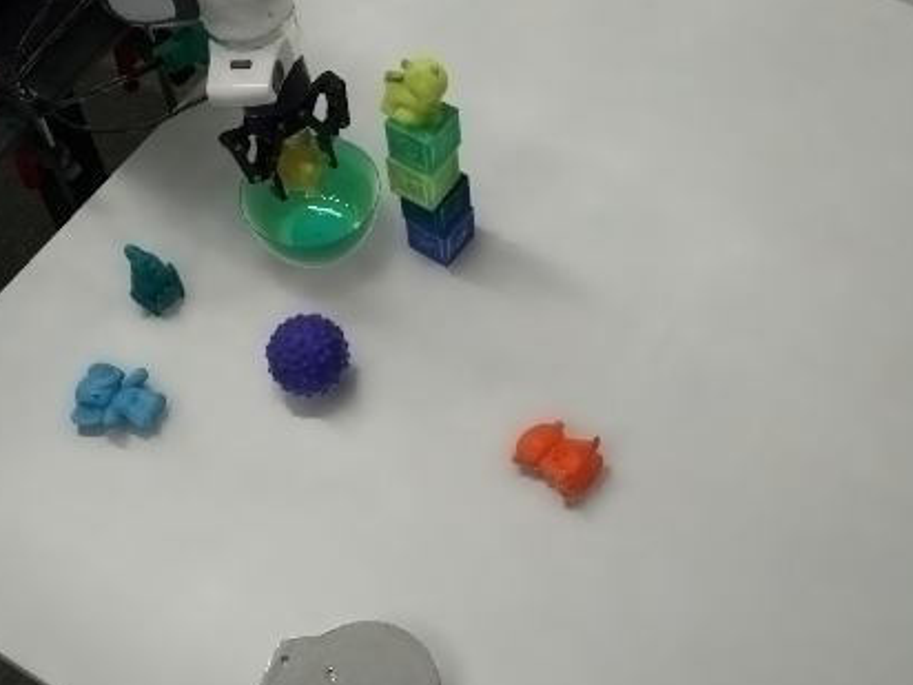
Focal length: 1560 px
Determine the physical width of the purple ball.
About 0.3 feet
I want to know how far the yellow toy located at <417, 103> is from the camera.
About 5.0 feet
